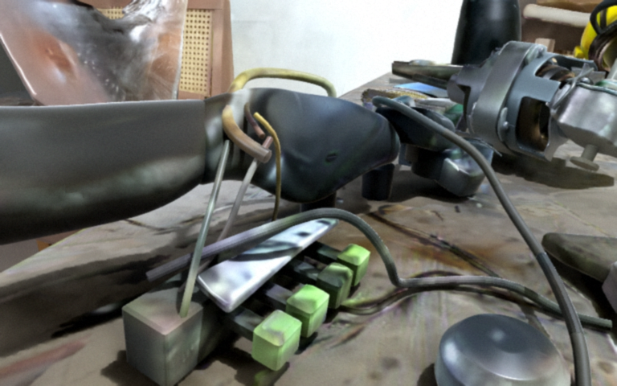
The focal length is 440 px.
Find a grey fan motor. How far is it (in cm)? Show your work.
Location: (537, 92)
Opposite edges: (508, 153), (527, 42)
Span in pixels = sqrt((527 - 508)^2 + (153 - 42)^2) = 113 px
Real span ≈ 7.9 cm
Depth = focal length * real span / span in pixels = 440 * 7.9 / 113 = 30.8 cm
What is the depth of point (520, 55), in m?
0.298
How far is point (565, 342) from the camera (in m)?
0.151
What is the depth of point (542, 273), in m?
0.191
